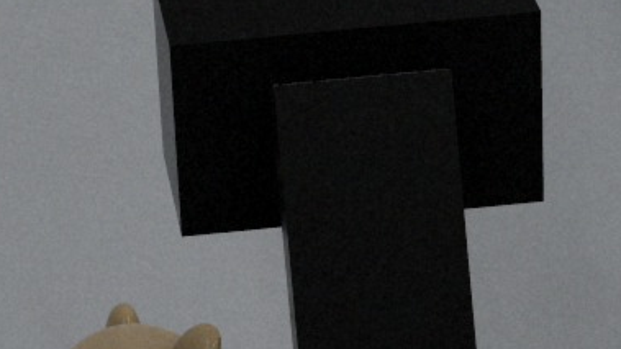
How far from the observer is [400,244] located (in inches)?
16.06

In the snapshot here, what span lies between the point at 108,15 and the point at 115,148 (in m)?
0.041

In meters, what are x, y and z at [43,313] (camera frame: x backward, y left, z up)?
(-0.658, 0.048, -0.025)

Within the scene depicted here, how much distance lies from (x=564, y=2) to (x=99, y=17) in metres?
0.093

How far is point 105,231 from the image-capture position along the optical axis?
26.58 inches

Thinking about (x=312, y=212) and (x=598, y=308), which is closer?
(x=312, y=212)

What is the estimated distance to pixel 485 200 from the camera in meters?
0.420

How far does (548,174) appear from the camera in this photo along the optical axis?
27.08 inches

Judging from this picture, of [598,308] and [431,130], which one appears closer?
[431,130]

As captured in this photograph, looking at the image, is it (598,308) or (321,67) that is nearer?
(321,67)

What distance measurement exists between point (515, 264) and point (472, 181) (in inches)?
9.88

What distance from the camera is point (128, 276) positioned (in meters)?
0.666

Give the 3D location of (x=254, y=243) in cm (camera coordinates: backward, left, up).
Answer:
(-67.3, 1.0, -1.3)

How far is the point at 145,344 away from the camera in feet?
1.634

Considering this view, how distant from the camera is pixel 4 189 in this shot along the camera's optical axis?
26.93 inches

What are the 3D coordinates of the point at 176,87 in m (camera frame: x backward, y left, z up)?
(-0.409, 0.015, 0.010)

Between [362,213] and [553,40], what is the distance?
0.315m

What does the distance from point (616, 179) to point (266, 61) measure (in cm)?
28.5

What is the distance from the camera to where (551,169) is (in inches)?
27.12

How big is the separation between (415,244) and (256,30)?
3.0cm

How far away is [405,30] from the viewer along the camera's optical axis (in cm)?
40.9
